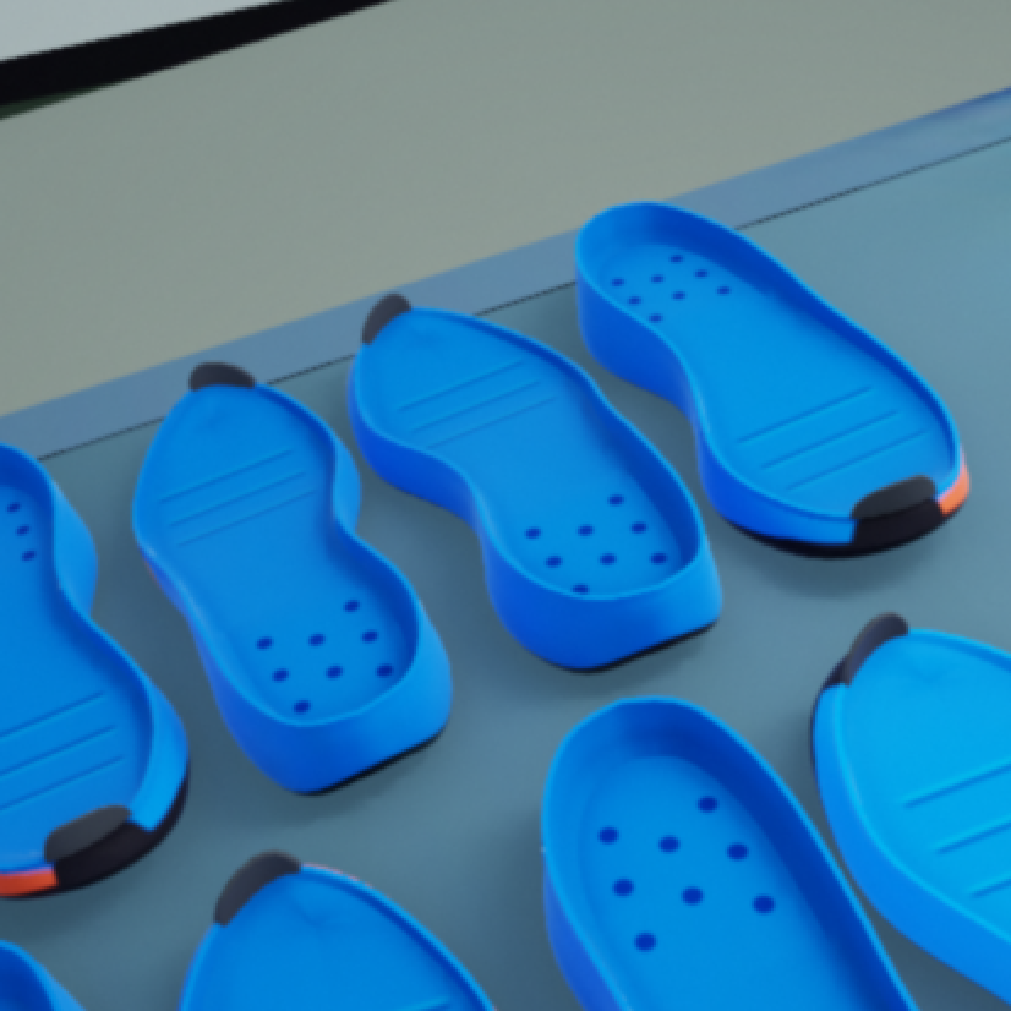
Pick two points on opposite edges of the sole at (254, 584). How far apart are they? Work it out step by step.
Actual span ~ 6.7 cm
Opposite edges: (186, 619), (356, 533)
Apparent span = sqrt((356 - 186)**2 + (619 - 533)**2) = 191 px
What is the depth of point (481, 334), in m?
0.60
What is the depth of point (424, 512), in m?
0.55
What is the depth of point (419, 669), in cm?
43.1
